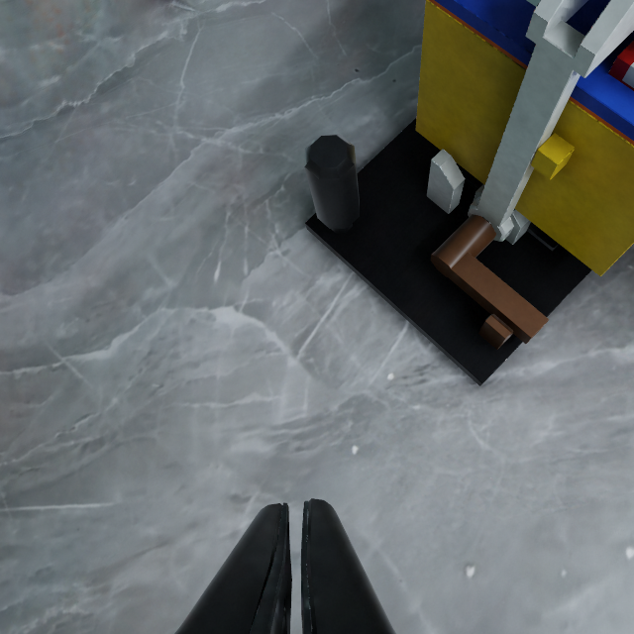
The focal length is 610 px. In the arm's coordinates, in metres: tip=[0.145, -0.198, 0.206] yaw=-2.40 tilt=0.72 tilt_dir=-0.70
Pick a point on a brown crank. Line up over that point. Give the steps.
Brown crank: pixel (517, 309)
Spot straight below the gripper: (357, 510)
Gap right in the image ~ 0.074 m
Gap up in the image ~ 0.087 m
Image right, in the arm's axes = (cos(yaw), sin(yaw)) = (cos(-2.40), sin(-2.40)) = (-0.737, -0.675)
Image up, in the arm's axes = (-sin(yaw), cos(yaw)) = (0.675, -0.737)
Move = gap right * image right + gap up * image up = 0.074 * (-0.737, -0.675) + 0.087 * (0.675, -0.737) = (0.004, -0.114) m
New position = tip + move = (0.145, -0.198) + (0.004, -0.114) = (0.149, -0.312) m
Length of the move = sqrt(0.004**2 + (-0.114)**2) = 0.114 m
Lined up before the move (within 0.02 m)? 0.114 >= 0.02, so no
